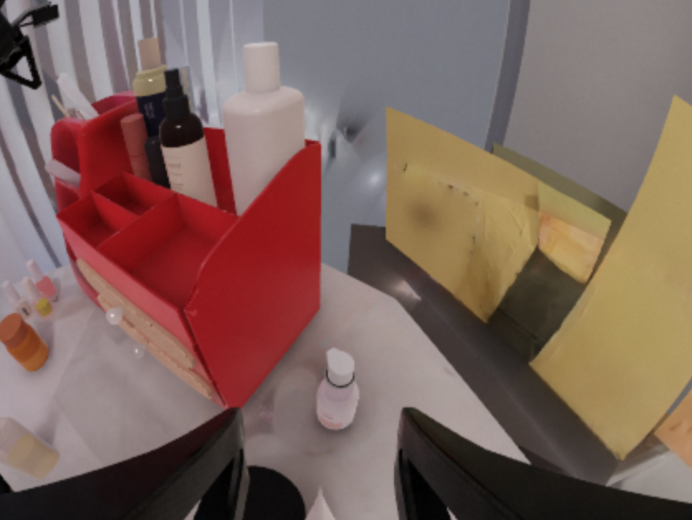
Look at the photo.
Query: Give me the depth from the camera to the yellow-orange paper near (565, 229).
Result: The depth is 0.437 m.
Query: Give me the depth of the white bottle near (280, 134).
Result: The depth is 0.227 m.
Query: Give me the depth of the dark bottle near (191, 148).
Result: The depth is 0.262 m.
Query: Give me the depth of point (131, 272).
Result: The depth is 0.261 m.
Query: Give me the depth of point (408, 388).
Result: The depth is 0.349 m.
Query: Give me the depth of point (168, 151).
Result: The depth is 0.258 m.
